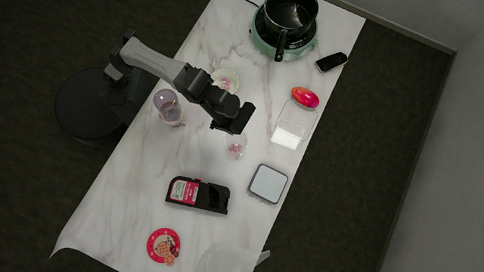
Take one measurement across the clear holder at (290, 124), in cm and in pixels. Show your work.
True size ≈ 13.1 cm
Edges: (277, 118), (309, 133)
Apparent size = √((309 − 277)² + (133 − 118)²) = 35 px
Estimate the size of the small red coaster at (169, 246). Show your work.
True size ≈ 11.6 cm
Edges: (158, 262), (169, 228)
Apparent size = √((169 − 158)² + (262 − 228)²) = 36 px
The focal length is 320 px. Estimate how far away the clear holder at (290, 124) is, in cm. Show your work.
Depth = focal length × true size / apparent size = 320 × 13.1 / 35 = 119.8 cm
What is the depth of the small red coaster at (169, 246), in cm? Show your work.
Depth = focal length × true size / apparent size = 320 × 11.6 / 36 = 103.1 cm
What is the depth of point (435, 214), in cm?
148.4
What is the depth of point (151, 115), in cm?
123.7
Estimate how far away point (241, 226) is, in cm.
112.5
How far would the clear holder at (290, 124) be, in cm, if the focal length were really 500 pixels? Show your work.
Depth = focal length × true size / apparent size = 500 × 13.1 / 35 = 187.1 cm
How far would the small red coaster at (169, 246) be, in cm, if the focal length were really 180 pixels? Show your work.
Depth = focal length × true size / apparent size = 180 × 11.6 / 36 = 58.0 cm
